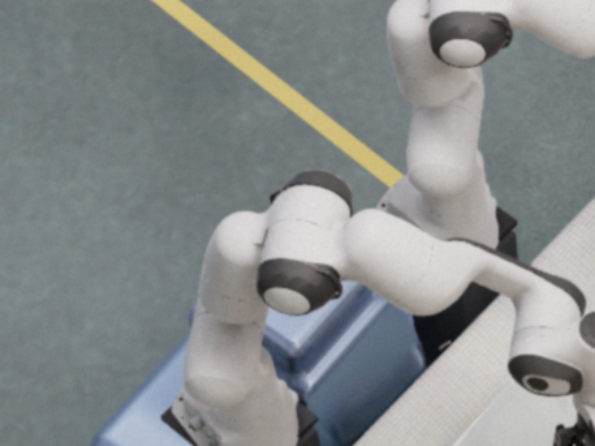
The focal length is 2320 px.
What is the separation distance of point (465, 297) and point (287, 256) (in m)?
0.832

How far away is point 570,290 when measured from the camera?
3.398 meters

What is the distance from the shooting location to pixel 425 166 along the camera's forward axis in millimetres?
3638

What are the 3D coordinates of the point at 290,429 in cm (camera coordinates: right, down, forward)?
(-1.1, 33.8, 379.9)

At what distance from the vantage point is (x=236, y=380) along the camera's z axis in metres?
3.480

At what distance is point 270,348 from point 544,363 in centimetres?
73.8

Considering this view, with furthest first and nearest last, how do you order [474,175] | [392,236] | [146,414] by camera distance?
1. [146,414]
2. [474,175]
3. [392,236]

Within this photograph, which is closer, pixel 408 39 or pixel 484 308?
pixel 408 39

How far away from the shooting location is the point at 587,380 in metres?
3.336

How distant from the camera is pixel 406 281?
322.5 cm

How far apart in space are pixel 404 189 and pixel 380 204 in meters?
0.091

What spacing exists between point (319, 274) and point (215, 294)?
0.227 meters

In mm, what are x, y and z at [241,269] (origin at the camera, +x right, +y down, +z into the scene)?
(-80, 66, 3310)

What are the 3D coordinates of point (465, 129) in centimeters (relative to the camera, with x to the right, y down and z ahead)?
(26.5, -14.7, 366.7)

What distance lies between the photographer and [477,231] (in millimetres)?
3910

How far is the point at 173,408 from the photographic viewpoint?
3.875 metres

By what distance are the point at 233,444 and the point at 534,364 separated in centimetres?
63.1

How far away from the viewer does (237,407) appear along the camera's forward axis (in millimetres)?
3654

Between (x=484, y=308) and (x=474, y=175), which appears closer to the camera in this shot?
(x=474, y=175)

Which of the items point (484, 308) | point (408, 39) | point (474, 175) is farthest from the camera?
point (484, 308)

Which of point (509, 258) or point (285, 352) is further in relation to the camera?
point (285, 352)

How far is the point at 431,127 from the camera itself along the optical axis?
366.1cm

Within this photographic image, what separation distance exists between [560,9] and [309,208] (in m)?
0.483
